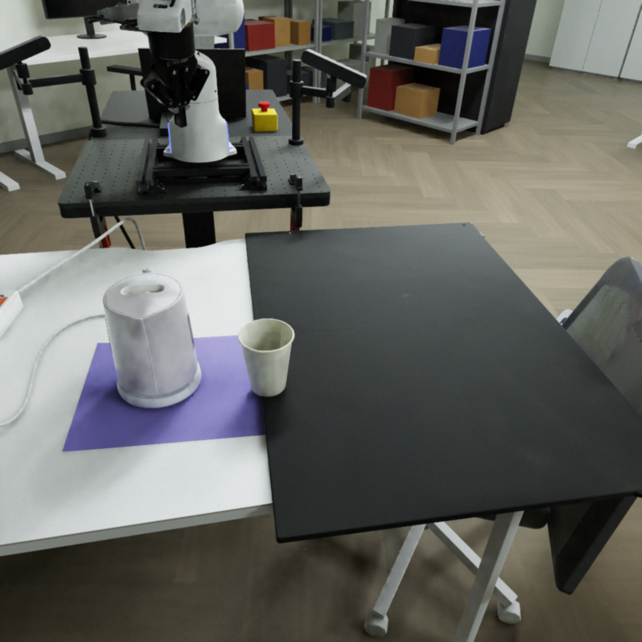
> How wide must the gripper open to fit around the emergency stop box at x=266, y=123? (Unit: cm)
8.5 cm
> Based on this photo, what's the distance between the white power cord at x=35, y=367 and the white paper cup at x=263, y=347? (Unit: cm)
40.4 cm
> Quick check: width of the white paper cup at x=263, y=347? (Unit: cm)
7.5 cm
